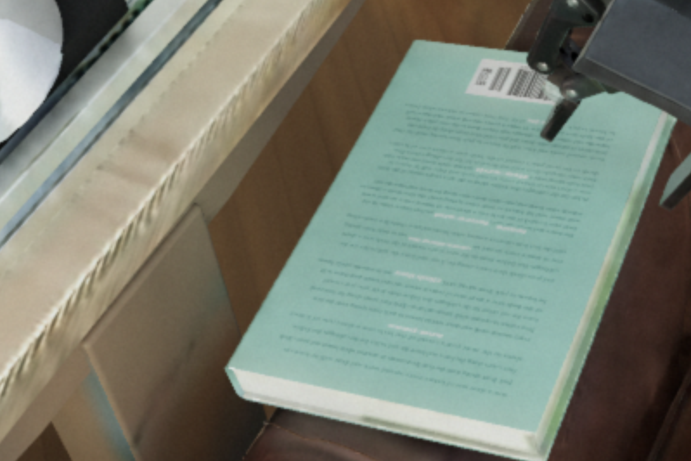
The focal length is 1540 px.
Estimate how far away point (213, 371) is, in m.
0.878
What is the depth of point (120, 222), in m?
0.719
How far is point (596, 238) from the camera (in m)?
0.757
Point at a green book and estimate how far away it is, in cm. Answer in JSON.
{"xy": [461, 278], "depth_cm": 75.2}
